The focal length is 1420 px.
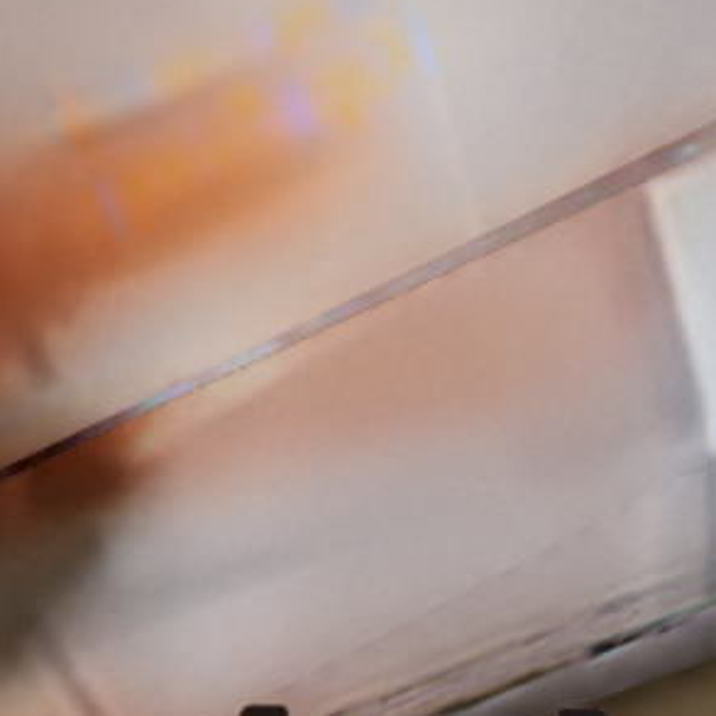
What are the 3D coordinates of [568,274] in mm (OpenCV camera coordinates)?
(25, -10, 172)

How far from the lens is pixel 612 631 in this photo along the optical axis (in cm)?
20.3

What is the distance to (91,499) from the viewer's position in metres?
0.160

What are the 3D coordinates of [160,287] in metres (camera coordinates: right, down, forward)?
(-0.021, -0.007, 0.149)

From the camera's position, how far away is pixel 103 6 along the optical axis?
0.445 ft

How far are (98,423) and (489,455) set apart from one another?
5.0cm

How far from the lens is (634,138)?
16.5 centimetres

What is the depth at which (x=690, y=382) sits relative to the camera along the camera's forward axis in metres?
0.186

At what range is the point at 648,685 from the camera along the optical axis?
20.9 cm

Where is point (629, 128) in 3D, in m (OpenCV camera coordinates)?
(0.031, -0.026, 0.164)

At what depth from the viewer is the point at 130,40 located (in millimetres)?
138

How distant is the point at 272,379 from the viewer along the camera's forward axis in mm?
162

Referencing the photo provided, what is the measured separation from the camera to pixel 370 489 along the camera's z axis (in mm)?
174
